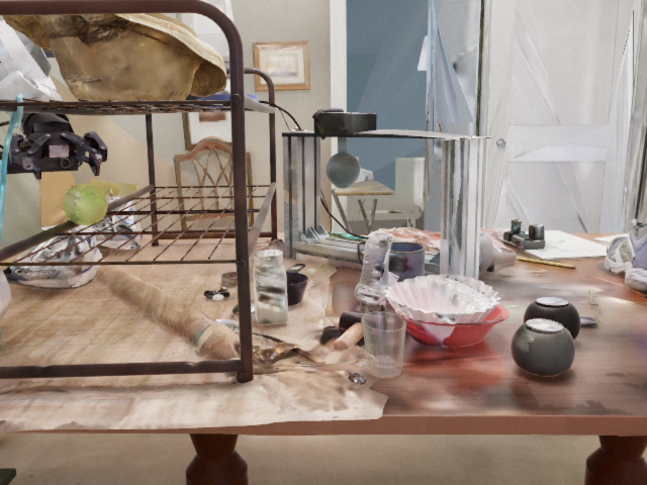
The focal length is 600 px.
How far into the scene is the white paper filters near (442, 292), counting from the camera?
Approximately 86.1 cm
delta depth pixel (341, 169) vs the candle holder near (558, 352)?
Approximately 50.7 cm
Depth reading at the yellow-green tennis ball near (83, 211)?
Approximately 88.3 cm
What is the distance between the camera and the jar near (267, 313)?
Approximately 85.9 cm
Which has the lower depth value, the dark brown wire rack near (30, 7) or pixel (320, 268)?
The dark brown wire rack near (30, 7)
Between the red bowl near (463, 330) and pixel (239, 484), what's closest to the camera?
The red bowl near (463, 330)
